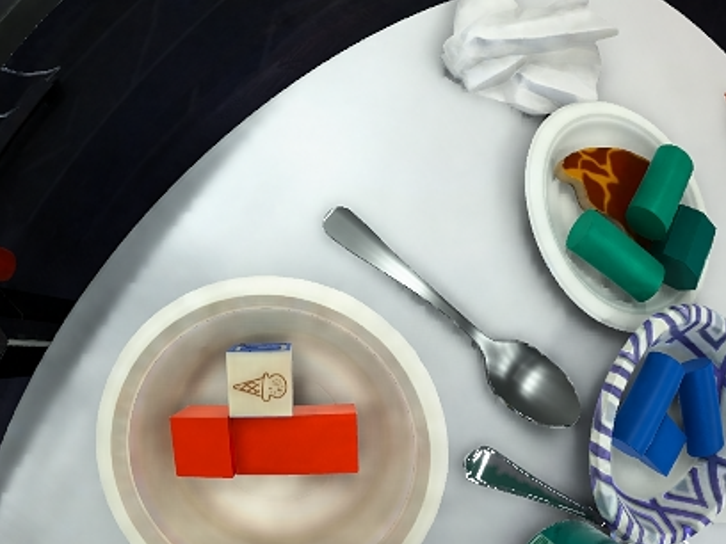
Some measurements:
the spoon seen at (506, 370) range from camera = 24.4 centimeters.
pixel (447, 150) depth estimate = 26.5 centimeters.
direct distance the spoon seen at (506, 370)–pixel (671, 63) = 30.5 centimeters.
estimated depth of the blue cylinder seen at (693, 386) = 22.6 centimeters.
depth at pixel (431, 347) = 24.5 centimeters.
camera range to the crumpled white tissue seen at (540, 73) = 26.2 centimeters.
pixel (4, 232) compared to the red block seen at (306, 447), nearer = The red block seen at (306, 447).
